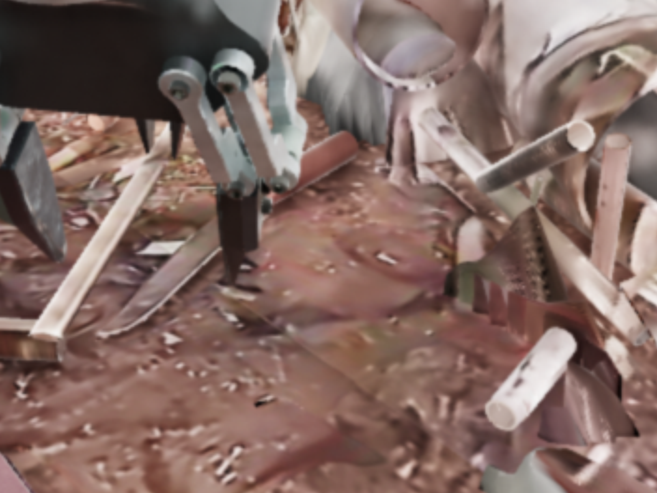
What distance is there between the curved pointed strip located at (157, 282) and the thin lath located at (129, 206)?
About 9.7 centimetres.
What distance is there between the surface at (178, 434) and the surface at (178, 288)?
About 11.3 centimetres.
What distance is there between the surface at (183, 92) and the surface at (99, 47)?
About 2.4 centimetres.
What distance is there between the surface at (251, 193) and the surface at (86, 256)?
About 17.3 centimetres.
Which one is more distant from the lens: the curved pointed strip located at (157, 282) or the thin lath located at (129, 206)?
The curved pointed strip.
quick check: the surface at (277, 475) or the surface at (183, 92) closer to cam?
The surface at (183, 92).
